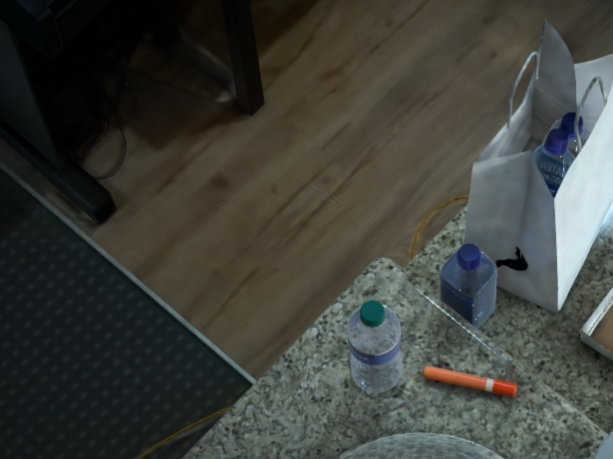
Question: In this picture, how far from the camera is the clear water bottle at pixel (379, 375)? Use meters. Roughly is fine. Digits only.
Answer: 2.4

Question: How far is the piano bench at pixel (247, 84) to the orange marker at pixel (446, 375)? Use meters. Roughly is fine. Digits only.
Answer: 1.3

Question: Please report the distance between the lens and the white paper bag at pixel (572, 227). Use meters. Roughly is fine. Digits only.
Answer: 2.4

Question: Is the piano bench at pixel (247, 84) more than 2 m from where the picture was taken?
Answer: Yes.

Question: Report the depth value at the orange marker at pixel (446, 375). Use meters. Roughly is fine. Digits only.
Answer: 2.4

